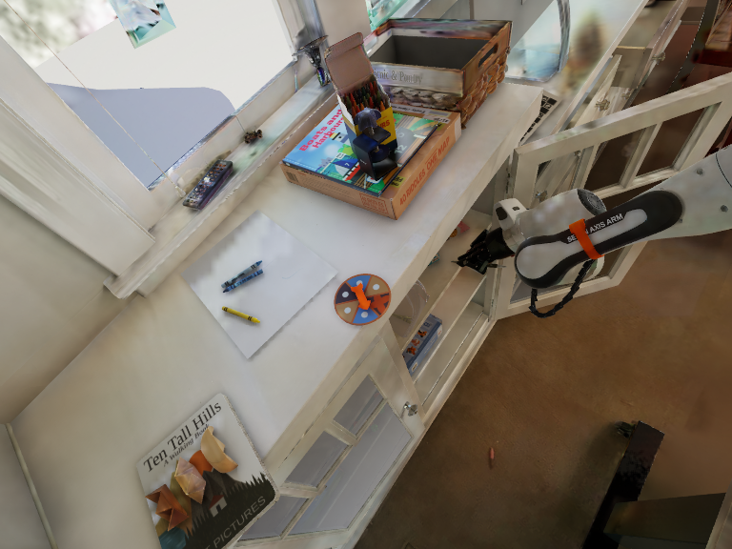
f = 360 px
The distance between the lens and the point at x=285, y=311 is 61.9 cm.
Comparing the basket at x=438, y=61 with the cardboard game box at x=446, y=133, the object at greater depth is the basket.
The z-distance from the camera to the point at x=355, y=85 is 62.4 cm.
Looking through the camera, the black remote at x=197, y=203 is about 69.6 cm away.
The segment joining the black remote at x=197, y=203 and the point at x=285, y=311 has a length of 29.7 cm.
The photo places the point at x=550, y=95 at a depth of 105.5 cm.
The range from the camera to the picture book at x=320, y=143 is 75.8 cm.
